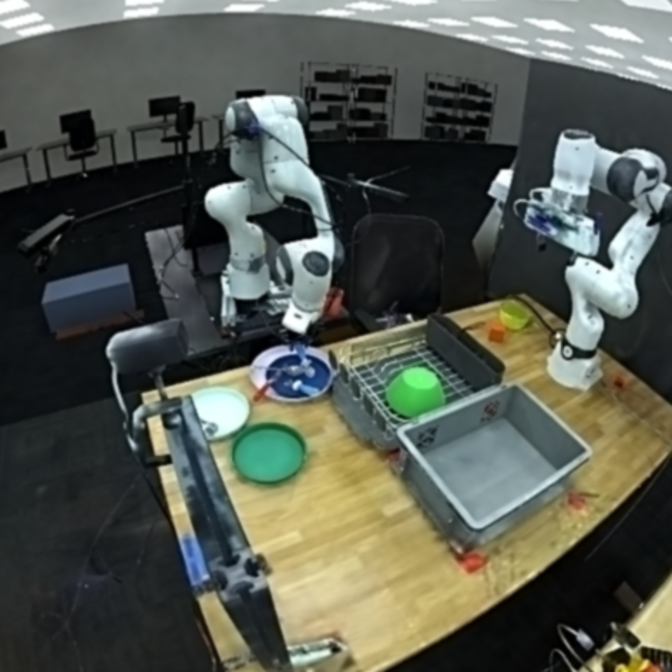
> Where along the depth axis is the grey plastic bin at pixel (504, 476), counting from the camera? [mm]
950 mm
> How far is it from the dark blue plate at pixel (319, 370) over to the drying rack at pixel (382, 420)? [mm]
365 mm
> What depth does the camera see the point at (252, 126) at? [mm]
924 mm
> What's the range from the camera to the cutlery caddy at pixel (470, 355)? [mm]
1105 mm
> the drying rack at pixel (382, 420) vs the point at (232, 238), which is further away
The point at (232, 238)
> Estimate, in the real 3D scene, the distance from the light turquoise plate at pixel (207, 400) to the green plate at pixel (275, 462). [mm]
286 mm
